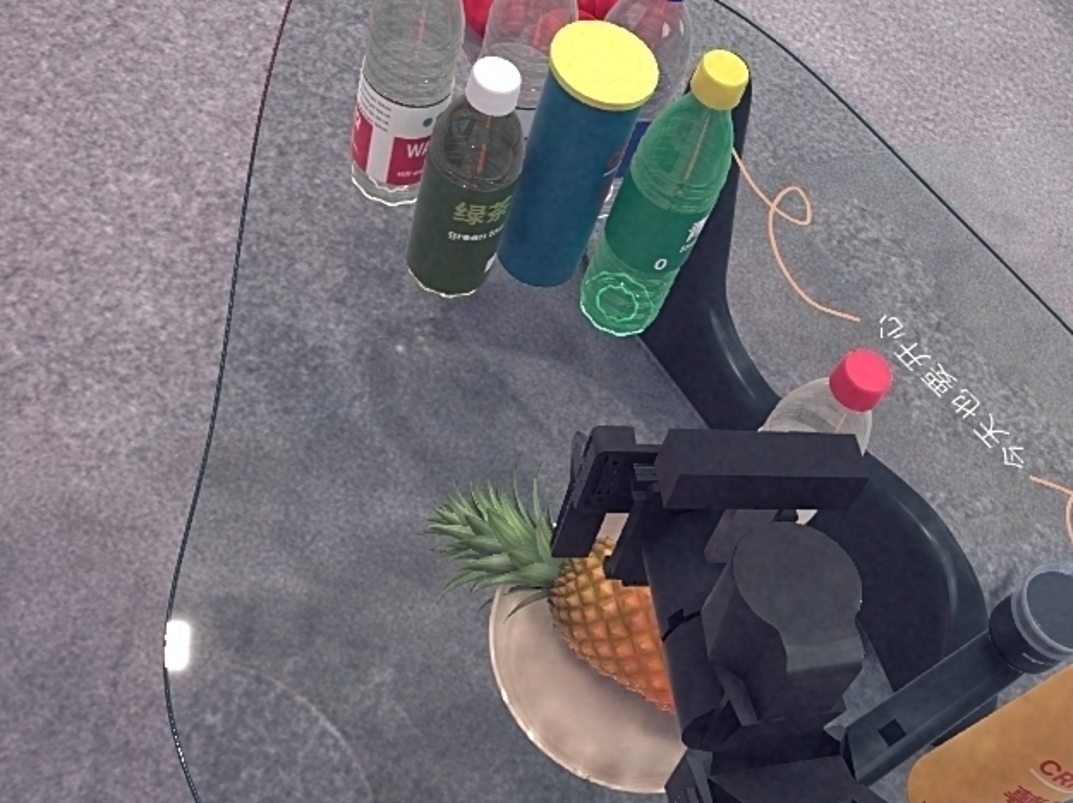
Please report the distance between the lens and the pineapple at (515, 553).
Approximately 77.6 centimeters.
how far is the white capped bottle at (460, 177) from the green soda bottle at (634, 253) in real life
Approximately 13.0 centimeters.
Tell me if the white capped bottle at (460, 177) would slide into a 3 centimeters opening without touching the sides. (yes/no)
No.
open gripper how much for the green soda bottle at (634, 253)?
Approximately 6.2 centimeters.
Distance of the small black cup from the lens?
Approximately 90.5 centimeters.
